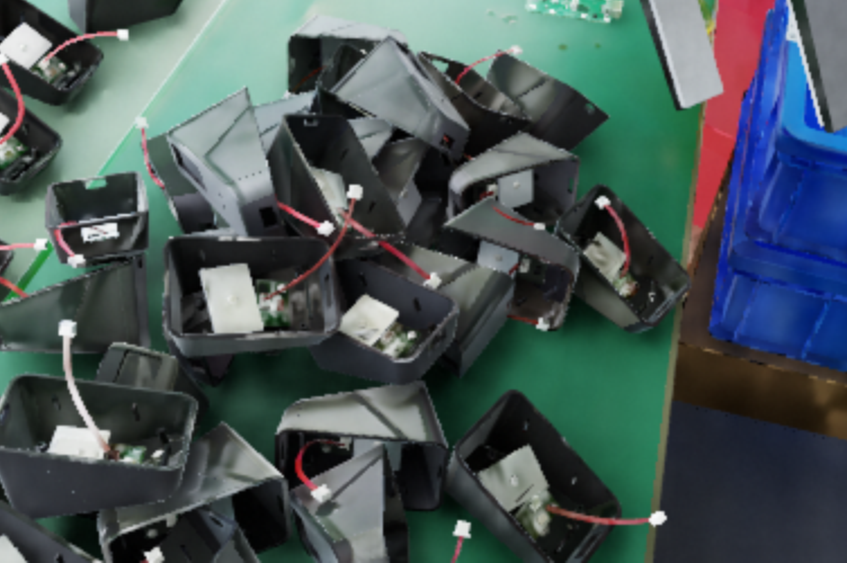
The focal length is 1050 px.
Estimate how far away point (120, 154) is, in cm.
54.2
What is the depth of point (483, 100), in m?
0.57
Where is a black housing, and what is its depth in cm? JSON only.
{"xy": [122, 1], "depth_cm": 61.1}
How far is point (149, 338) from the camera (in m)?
0.46
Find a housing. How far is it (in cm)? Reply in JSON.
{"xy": [557, 109], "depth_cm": 53.7}
